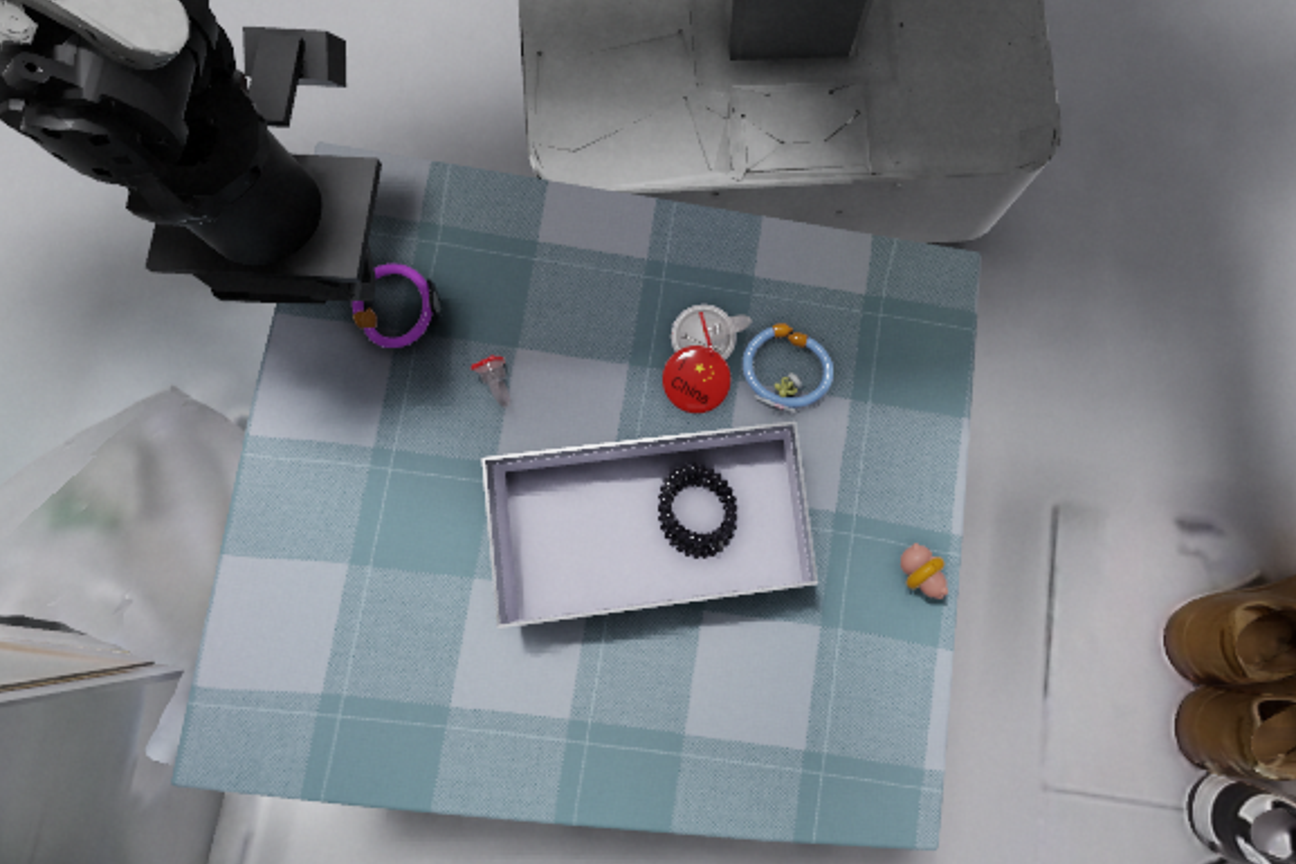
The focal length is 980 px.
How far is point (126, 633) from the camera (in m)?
0.90
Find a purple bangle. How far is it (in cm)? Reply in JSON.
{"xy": [371, 333], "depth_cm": 62.4}
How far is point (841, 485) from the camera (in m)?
0.65
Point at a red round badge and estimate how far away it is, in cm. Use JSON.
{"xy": [688, 366], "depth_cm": 64.4}
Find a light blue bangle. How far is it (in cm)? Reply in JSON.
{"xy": [805, 339], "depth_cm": 65.7}
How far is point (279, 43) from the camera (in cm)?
48.9
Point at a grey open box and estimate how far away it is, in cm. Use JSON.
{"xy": [555, 557], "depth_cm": 62.4}
